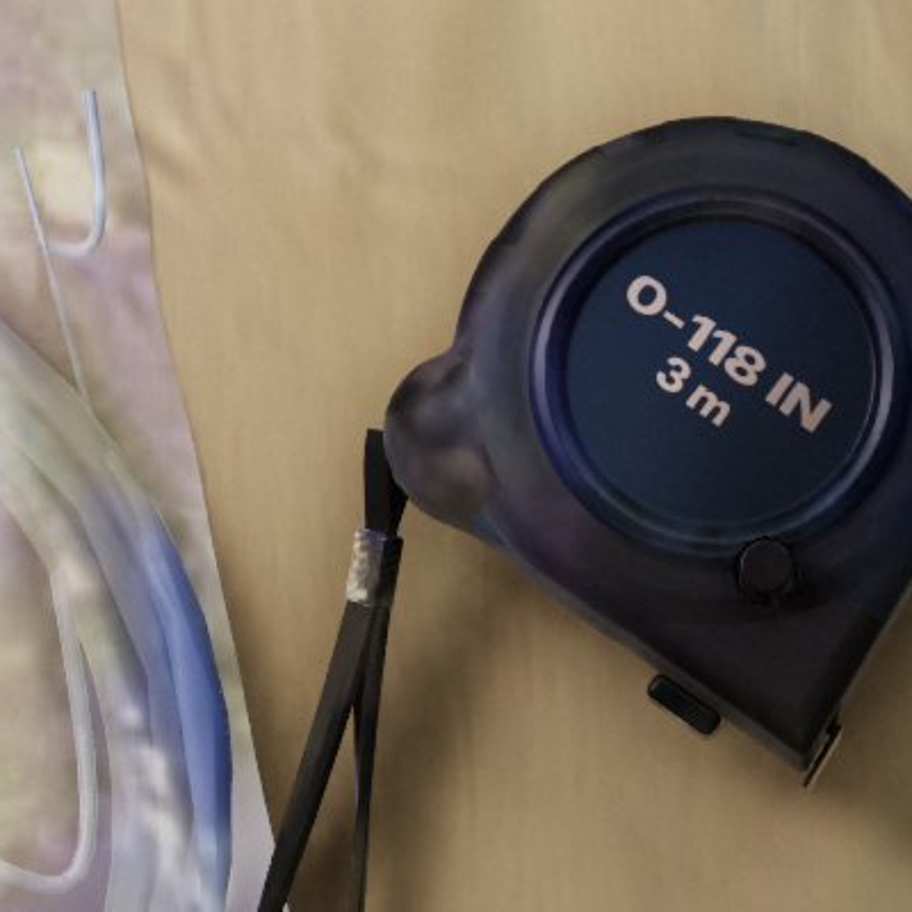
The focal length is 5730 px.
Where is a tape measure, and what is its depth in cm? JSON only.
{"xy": [696, 427], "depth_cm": 63.5}
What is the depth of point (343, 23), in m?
0.68
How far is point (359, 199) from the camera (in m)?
0.68
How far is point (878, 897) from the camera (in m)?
0.66
